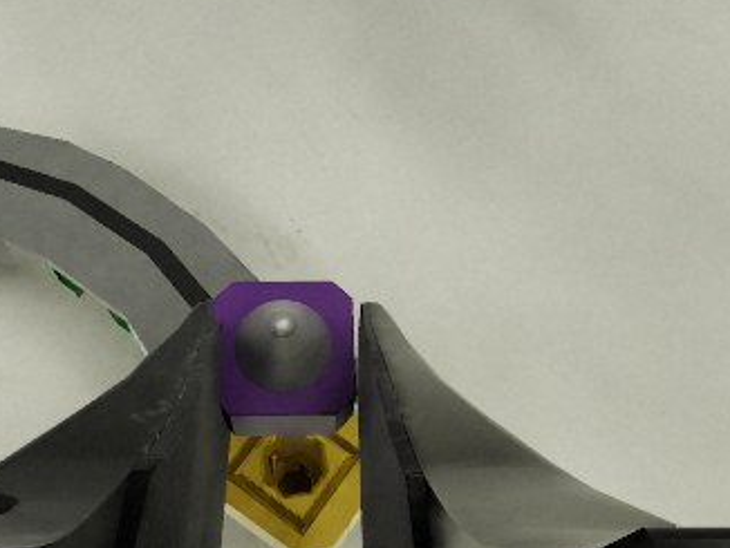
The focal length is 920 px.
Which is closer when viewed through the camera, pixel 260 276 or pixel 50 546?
pixel 50 546

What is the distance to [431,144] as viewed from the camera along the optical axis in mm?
270

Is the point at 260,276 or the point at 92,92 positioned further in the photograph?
the point at 92,92

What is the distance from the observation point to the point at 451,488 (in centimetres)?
8.1

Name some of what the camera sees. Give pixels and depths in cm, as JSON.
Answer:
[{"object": "stud", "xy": [276, 329], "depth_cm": 12.6}, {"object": "yellow lug", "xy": [274, 468], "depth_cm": 19.1}]

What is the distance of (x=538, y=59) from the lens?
0.936 feet

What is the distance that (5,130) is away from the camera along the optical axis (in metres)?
0.214

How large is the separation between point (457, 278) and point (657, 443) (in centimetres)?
6.5

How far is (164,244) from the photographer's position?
8.01 inches

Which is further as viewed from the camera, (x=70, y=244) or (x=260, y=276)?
(x=260, y=276)

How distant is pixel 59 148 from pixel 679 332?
0.541 ft

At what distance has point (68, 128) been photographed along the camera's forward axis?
0.266 m

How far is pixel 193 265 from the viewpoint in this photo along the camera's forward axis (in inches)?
7.95

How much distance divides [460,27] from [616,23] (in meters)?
0.049

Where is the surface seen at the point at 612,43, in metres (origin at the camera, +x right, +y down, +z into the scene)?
(0.076, -0.071, 0.289)

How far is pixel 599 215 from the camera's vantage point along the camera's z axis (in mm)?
263

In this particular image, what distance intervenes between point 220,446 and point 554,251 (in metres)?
0.148

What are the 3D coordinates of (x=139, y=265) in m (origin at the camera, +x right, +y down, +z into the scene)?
(-0.050, -0.002, 0.201)
